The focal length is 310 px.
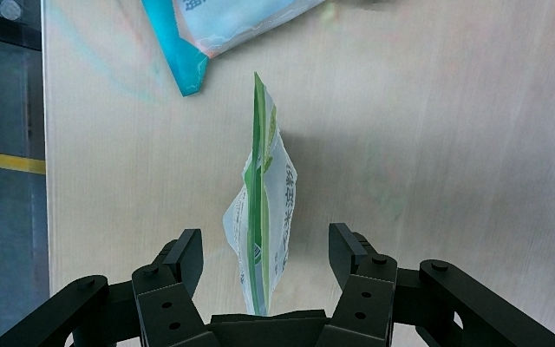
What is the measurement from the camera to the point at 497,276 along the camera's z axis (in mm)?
342

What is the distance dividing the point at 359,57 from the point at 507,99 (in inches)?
6.01

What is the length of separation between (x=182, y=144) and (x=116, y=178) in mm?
72

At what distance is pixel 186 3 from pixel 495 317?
260 mm

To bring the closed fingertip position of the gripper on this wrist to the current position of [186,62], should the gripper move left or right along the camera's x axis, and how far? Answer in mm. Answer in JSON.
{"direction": "left", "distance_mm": 71}

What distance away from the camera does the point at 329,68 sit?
0.948 ft

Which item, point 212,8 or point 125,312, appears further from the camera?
point 212,8

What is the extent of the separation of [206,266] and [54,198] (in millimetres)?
162

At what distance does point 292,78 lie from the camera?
0.949 feet

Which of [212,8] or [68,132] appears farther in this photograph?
[68,132]

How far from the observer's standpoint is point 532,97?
30.4 centimetres

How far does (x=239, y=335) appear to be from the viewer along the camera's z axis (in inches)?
2.99

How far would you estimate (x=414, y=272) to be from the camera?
11.0cm

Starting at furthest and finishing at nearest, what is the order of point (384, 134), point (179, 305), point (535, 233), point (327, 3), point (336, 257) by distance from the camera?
1. point (535, 233)
2. point (384, 134)
3. point (327, 3)
4. point (336, 257)
5. point (179, 305)

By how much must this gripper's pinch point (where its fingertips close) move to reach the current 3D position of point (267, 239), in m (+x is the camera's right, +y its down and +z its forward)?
(0.001, -0.002, 0.001)

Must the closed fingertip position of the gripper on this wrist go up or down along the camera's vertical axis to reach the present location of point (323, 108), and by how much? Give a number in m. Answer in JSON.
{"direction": "up", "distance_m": 0.096}

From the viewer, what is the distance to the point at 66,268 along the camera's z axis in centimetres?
31.6

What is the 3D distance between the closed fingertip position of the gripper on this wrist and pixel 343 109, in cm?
18.7

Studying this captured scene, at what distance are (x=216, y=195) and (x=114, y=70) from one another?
14.6cm

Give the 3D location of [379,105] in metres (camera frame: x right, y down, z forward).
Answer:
(0.098, -0.065, 0.298)

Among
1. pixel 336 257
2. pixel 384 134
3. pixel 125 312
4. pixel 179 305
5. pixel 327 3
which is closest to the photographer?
pixel 179 305

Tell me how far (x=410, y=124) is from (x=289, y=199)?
0.560 ft

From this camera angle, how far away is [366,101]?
29.7 cm

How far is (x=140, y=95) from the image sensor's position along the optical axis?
286 mm

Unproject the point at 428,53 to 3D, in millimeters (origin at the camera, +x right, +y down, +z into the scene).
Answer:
(141, -112, 290)

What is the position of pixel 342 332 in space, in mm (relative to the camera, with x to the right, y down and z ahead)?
(13, 33, 64)

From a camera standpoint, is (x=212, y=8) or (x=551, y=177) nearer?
(x=212, y=8)
